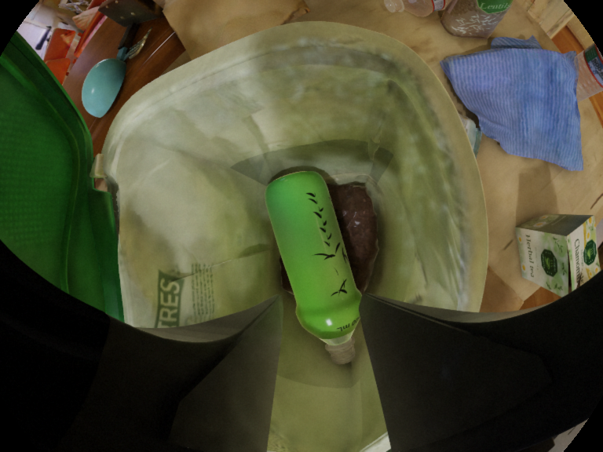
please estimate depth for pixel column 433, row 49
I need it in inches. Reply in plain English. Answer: It's roughly 9.6 in from the lens.
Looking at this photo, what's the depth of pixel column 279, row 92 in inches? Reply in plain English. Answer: I'd say 4.2 in.
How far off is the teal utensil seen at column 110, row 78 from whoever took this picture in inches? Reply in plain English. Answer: It's about 6.9 in away.
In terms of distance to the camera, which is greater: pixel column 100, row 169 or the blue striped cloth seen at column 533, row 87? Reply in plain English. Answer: The blue striped cloth seen at column 533, row 87, by depth.
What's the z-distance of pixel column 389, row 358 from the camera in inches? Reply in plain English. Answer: Close to 2.6 in.
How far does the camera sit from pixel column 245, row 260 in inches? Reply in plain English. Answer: The depth is 8.2 in.
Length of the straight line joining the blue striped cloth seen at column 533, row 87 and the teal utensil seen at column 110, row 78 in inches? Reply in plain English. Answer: Roughly 21.4 in.
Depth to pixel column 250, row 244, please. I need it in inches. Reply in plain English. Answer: Looks like 8.7 in.
